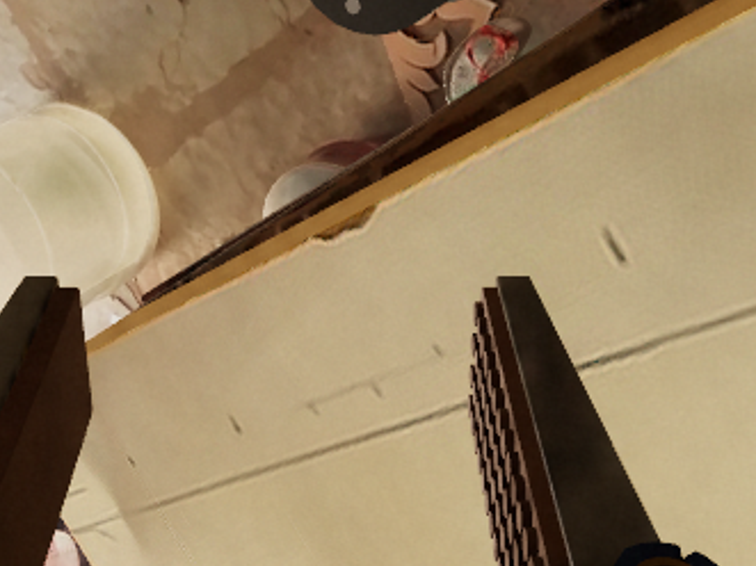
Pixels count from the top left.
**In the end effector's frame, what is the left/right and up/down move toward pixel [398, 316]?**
2.1cm to the right, then 4.1cm down

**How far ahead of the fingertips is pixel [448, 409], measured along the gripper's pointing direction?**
6.9cm

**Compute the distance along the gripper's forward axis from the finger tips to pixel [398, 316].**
7.5cm

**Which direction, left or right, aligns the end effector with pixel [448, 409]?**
right

